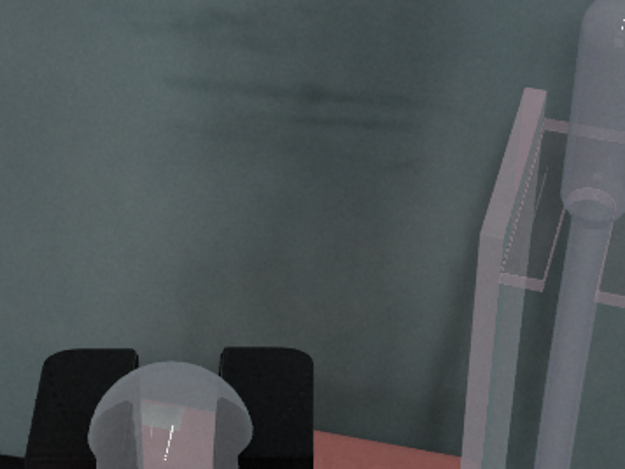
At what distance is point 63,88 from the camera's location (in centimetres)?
46.8

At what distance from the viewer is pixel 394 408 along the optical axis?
535mm

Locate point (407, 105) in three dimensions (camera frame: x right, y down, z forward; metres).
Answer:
(0.022, -0.030, 0.451)

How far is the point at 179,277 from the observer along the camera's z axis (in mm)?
511

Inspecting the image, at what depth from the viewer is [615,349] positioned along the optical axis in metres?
0.50

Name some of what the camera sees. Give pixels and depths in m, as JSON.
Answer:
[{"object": "long plastic dropper", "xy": [594, 158], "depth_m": 0.379}]

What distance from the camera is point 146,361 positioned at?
1.773 feet

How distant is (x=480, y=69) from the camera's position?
0.44 metres

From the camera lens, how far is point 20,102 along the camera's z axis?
18.69 inches

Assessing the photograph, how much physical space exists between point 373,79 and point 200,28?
1.62 inches

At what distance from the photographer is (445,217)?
0.48m

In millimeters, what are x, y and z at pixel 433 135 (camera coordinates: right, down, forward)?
(28, -23, 456)
